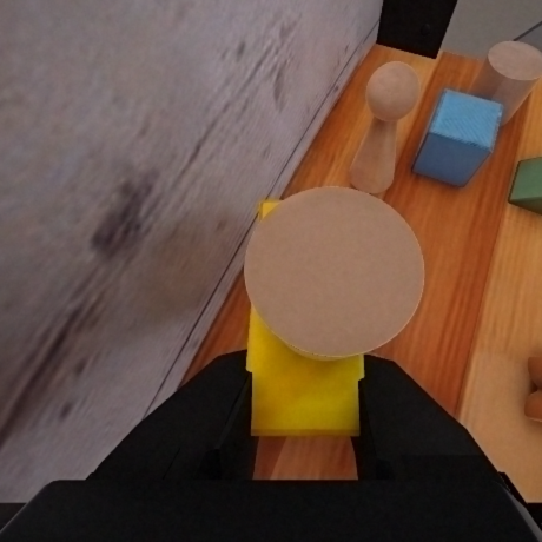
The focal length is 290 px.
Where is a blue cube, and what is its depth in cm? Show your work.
Location: (461, 141)
Opposite edges: (426, 127), (492, 149)
Apparent size = √((492 - 426)² + (149 - 127)²) = 70 px
Actual size ≈ 3.0 cm
Distance = focal length × actual size / apparent size = 290 × 3.0 / 70 = 12.4 cm
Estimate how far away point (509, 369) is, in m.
0.123
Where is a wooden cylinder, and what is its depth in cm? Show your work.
Location: (342, 277)
Opposite edges: (255, 311), (413, 232)
Apparent size = √((413 - 255)² + (311 - 232)²) = 177 px
Actual size ≈ 2.8 cm
Distance = focal length × actual size / apparent size = 290 × 2.8 / 177 = 4.6 cm
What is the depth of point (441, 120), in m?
0.135
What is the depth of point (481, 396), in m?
0.120
